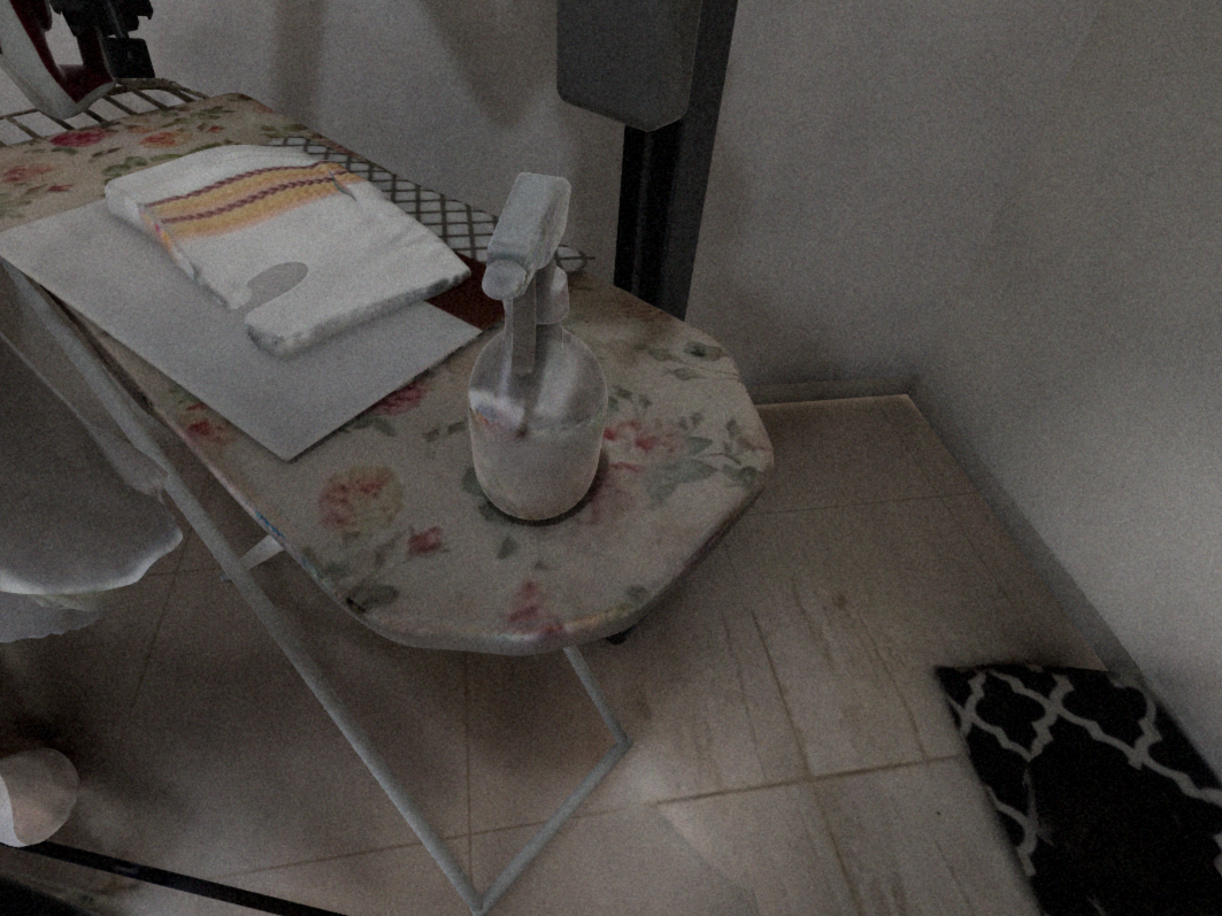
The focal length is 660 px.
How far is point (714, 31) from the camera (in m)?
0.881
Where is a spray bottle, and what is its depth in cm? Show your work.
Position in the image: (522, 459)
Opposite edges: (468, 406), (603, 430)
Size in pixels = √((603 − 468)² + (430 − 406)²) = 137 px
Real size ≈ 7.6 cm
Depth = focal length × real size / size in pixels = 660 × 7.6 / 137 = 36.6 cm
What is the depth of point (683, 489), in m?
0.449
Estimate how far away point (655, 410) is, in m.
0.502
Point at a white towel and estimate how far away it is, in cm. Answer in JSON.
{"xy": [333, 218], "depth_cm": 65.4}
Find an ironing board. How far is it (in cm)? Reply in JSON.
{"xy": [582, 567], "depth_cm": 40.2}
